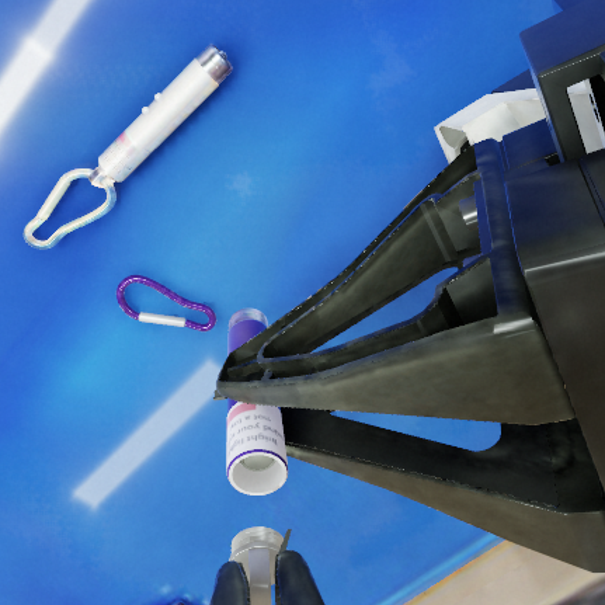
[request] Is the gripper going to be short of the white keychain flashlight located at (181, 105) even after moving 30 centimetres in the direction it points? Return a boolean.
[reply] false
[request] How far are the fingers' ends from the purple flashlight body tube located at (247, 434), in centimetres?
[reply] around 3.0 centimetres
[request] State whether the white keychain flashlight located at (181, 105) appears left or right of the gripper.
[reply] left
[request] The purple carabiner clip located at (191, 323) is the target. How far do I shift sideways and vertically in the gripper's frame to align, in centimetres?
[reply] left by 2.5 centimetres, down by 4.1 centimetres
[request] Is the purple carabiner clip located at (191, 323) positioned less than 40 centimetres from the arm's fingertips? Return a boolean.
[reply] true
